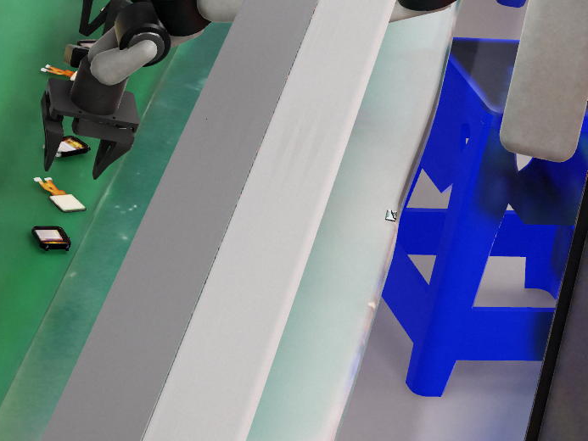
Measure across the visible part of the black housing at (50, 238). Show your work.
Actual size: about 4.1 cm
Edges: (34, 238), (69, 238)
Size in pixels = 69 - 34 = 35 px
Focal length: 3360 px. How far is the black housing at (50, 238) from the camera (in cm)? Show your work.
Depth = focal length * actual size / size in pixels = 3360 * 4.1 / 35 = 393.6 cm
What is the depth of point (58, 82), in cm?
380.3
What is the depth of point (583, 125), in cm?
509.6
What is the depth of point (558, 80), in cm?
397.0
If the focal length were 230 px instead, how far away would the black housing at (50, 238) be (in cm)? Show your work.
Depth = focal length * actual size / size in pixels = 230 * 4.1 / 35 = 26.9 cm
